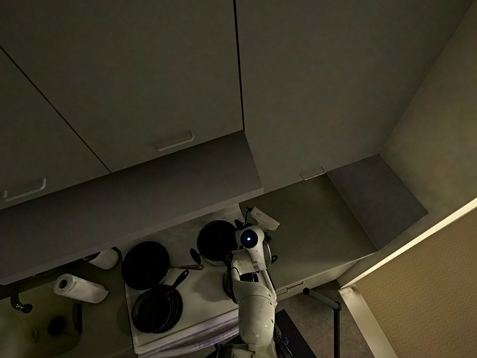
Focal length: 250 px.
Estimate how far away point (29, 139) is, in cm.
53.3
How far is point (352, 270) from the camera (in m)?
1.734
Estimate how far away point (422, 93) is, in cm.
81.8
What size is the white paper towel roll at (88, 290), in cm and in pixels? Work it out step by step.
Physical size ≈ 28.9 cm
Edges: (54, 282), (107, 295)
Size in pixels = √((107 − 54)² + (295 − 282)²) = 55 px
